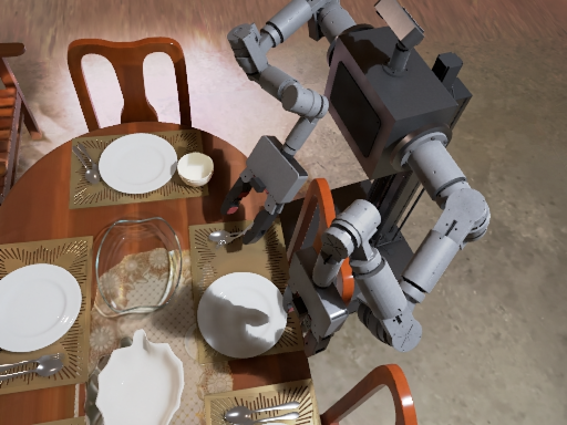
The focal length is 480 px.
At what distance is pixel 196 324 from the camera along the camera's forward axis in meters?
1.392

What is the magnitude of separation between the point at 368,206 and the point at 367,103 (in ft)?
1.376

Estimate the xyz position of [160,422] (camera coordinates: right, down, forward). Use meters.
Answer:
(-0.315, 0.535, 1.225)

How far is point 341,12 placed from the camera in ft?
4.613

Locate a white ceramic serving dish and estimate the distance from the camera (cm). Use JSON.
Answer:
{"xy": [135, 376], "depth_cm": 129.6}

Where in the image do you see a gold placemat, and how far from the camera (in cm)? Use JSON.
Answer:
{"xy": [74, 163], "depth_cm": 165.0}

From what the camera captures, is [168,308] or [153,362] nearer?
[153,362]

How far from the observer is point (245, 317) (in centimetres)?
141.6

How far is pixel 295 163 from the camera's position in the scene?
131.8 centimetres

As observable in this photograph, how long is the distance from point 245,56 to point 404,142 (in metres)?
0.510

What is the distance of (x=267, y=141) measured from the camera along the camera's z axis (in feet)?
4.399

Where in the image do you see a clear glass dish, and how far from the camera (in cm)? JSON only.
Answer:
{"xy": [124, 258], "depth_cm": 147.6}

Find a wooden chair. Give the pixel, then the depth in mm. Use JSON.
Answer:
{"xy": [141, 111], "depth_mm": 1773}

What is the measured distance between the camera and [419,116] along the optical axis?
1.153 metres

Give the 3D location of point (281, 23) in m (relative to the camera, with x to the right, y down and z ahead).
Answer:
(-0.005, -0.535, 1.362)

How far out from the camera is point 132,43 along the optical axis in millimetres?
1569

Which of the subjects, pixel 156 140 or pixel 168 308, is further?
pixel 156 140

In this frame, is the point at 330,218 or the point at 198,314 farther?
the point at 198,314

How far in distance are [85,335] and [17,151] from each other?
4.614 ft

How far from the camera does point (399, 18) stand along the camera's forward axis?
1062mm

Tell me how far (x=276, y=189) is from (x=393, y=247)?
89.1cm
